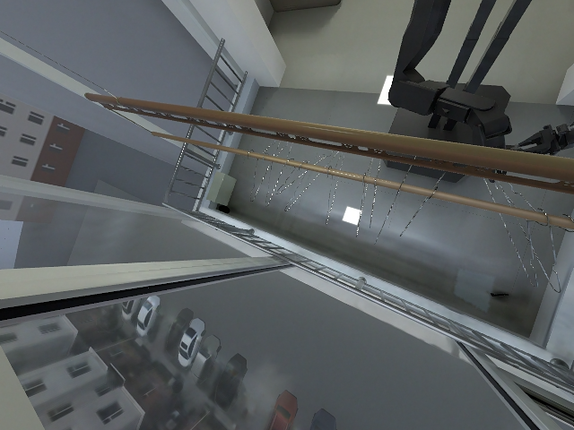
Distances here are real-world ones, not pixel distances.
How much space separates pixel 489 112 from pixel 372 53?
1.792 m

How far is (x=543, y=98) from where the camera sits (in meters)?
1.441

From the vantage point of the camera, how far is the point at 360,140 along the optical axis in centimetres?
48.1

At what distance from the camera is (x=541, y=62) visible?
4.838 ft

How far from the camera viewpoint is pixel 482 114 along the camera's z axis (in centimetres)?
64.5

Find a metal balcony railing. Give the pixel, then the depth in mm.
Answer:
(568, 375), 1070 mm

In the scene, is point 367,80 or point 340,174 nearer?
point 340,174

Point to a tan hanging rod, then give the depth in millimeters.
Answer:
(333, 172), 792 millimeters

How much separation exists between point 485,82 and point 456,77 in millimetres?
920

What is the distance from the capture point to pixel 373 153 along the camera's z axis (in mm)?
532

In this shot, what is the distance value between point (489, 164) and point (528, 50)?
206.9cm

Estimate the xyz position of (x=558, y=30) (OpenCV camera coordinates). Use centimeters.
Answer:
(188.5, -128.0, 146.4)

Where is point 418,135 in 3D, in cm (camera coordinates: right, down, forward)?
(92.9, -56.1, 149.0)

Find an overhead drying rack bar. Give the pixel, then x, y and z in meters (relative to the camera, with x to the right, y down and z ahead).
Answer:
[428, 150], at (0.284, -0.131, 0.424)

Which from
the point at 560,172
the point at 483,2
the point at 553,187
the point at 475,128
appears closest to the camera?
the point at 560,172

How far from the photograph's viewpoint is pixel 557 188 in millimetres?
398

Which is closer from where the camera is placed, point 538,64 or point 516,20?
point 516,20

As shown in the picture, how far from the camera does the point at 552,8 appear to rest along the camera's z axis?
4.902ft

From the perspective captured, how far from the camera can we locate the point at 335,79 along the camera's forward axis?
2068mm

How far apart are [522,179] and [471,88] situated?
38.42 inches
